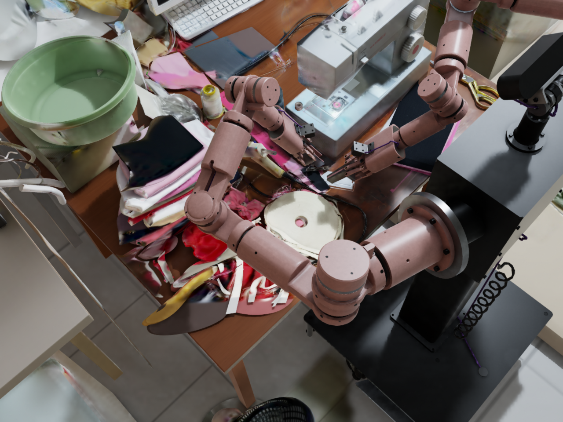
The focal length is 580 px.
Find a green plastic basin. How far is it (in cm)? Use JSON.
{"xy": [50, 101], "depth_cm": 145.4}
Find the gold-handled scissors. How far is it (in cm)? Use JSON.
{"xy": [470, 81], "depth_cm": 159.5}
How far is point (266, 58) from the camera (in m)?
1.669
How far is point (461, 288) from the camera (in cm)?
143.6
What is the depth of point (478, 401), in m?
1.729
